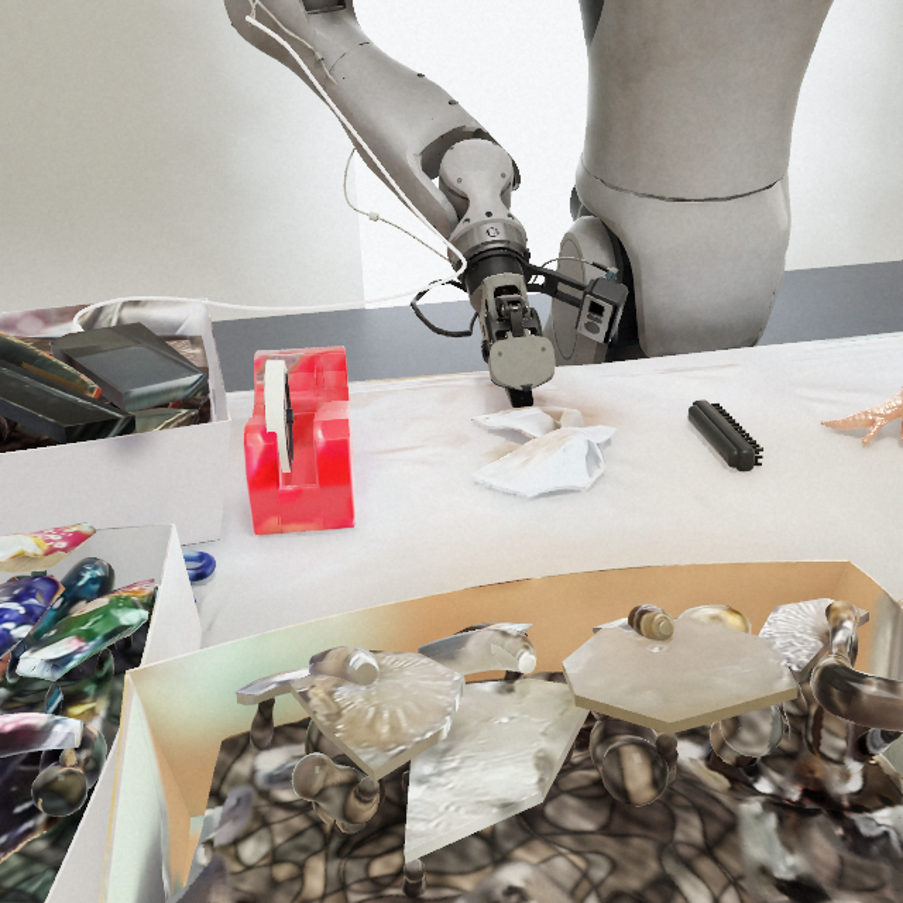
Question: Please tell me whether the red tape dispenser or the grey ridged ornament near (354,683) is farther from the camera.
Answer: the red tape dispenser

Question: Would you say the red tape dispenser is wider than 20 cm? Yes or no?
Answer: no

